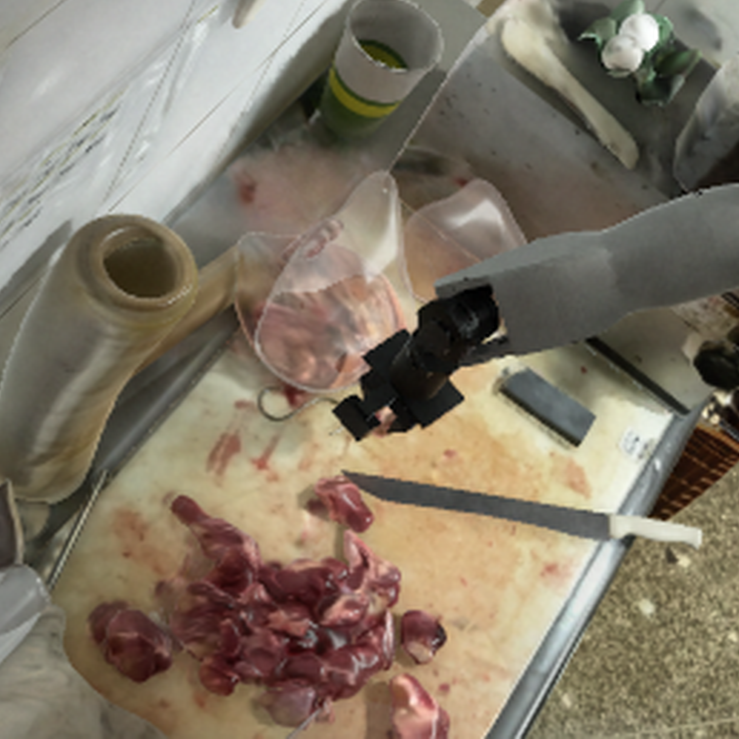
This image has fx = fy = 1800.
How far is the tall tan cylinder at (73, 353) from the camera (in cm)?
166.2
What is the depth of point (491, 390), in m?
2.171
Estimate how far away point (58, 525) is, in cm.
185.5
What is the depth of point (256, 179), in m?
2.202
